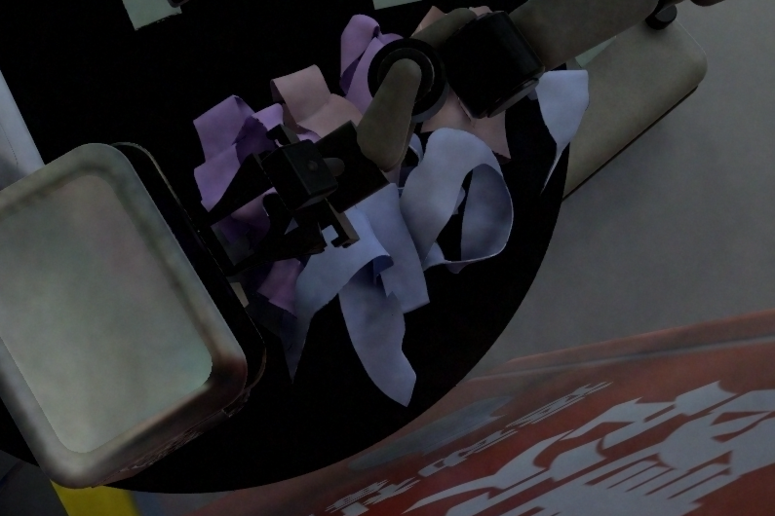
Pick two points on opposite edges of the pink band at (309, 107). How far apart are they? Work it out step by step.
True size: about 4.4 cm
Edges: (295, 121), (328, 89)
Apparent size = sqrt((328 - 295)^2 + (121 - 89)^2) = 46 px
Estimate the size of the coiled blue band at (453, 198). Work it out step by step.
True size: about 13.3 cm
Edges: (430, 135), (477, 261)
Apparent size = sqrt((477 - 430)^2 + (261 - 135)^2) = 134 px
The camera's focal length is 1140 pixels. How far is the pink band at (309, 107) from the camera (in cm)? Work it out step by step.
Distance = focal length * true size / apparent size = 1140 * 4.4 / 46 = 109.0 cm
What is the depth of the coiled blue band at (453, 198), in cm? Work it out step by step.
Distance = focal length * true size / apparent size = 1140 * 13.3 / 134 = 113.1 cm
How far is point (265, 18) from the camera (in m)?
1.16
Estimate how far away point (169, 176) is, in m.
1.14
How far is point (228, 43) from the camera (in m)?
1.16
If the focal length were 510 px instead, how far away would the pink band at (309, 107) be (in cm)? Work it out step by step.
Distance = focal length * true size / apparent size = 510 * 4.4 / 46 = 48.8 cm
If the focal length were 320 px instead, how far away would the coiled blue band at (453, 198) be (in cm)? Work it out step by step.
Distance = focal length * true size / apparent size = 320 * 13.3 / 134 = 31.8 cm
